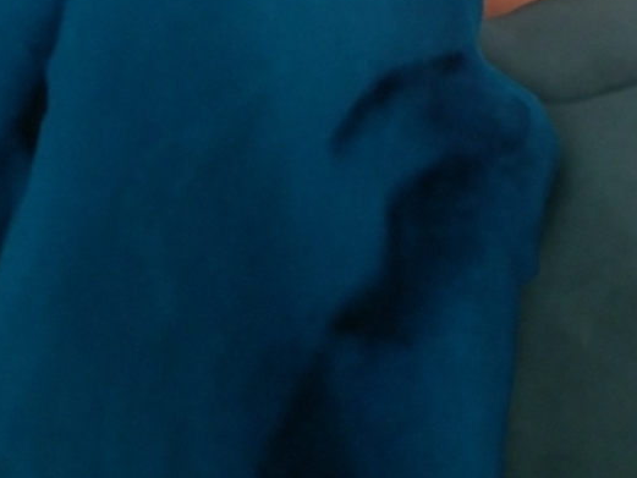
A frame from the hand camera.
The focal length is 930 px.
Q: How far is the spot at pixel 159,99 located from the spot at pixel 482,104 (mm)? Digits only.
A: 34
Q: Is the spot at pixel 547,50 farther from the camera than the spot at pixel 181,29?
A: yep
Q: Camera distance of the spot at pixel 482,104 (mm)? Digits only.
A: 97
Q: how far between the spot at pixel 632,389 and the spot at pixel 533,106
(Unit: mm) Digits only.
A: 33
